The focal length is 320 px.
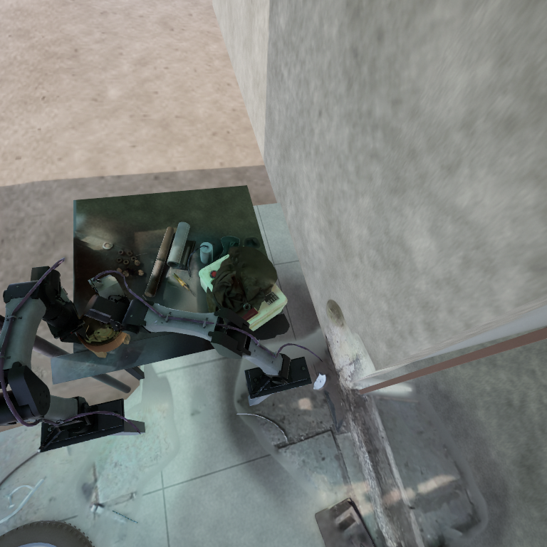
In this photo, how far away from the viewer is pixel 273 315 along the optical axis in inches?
47.25

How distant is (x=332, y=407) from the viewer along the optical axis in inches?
74.73

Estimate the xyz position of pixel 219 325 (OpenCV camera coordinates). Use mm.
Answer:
(-130, 126, 763)

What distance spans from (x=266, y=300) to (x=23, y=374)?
71.1 centimetres

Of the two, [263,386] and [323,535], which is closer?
[263,386]

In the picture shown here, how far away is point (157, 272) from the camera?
119.3cm

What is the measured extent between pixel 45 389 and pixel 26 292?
223 mm

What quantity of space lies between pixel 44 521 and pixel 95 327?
3.817 ft

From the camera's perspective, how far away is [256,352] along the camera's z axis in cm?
86.3

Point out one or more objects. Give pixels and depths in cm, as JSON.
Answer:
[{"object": "brown wooden handle", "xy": [159, 264], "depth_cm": 121.0}, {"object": "grey pipe", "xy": [181, 237], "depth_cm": 126.3}, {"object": "dark rag", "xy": [243, 258], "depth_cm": 118.7}, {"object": "pale green box", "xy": [275, 297], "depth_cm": 115.3}]

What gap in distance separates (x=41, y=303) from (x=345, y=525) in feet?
5.840

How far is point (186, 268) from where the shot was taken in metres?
1.252

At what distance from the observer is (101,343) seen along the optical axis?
941 millimetres

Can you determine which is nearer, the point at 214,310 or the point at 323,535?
the point at 214,310

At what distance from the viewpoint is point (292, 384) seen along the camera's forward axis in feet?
3.649

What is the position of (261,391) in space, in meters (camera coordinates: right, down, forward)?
(-0.040, 0.405, 1.086)

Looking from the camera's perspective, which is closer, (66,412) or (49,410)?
(49,410)

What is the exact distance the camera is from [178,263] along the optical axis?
1.224m
